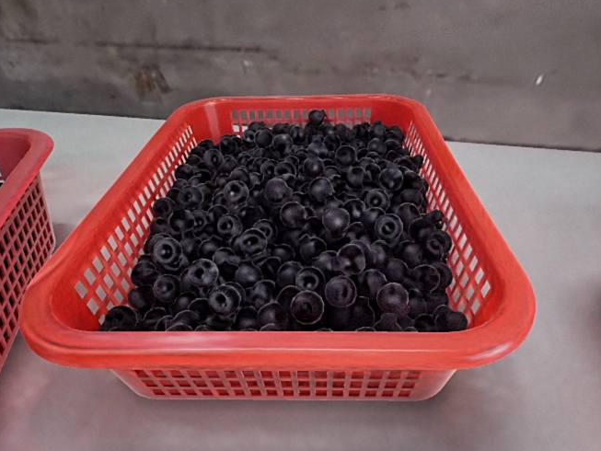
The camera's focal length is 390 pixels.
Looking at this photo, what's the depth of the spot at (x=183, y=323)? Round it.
Close to 9 inches.
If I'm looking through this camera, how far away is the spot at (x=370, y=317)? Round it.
Looks like 9 inches.
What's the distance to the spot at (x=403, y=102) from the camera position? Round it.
16 inches, roughly.
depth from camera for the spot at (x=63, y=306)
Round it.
Roughly 8 inches from the viewpoint.
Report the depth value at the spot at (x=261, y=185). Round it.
Depth: 12 inches.
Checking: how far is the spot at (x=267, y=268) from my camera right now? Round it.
About 10 inches from the camera.
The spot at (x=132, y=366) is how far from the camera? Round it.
About 7 inches.
